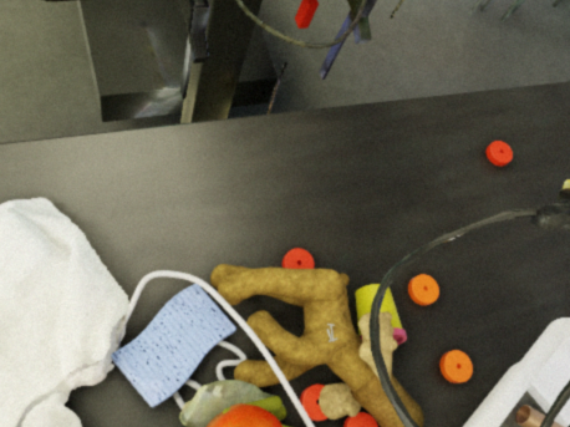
* **the blue sponge at pixel column 159, row 375 tip-to-tip length (millimeters):** 106
* **the blue sponge at pixel column 159, row 375 width across (millimeters):** 61
* **distance from the blue sponge at pixel column 159, row 375 to the white cord at pixel column 299, row 408 (millimeters):** 131
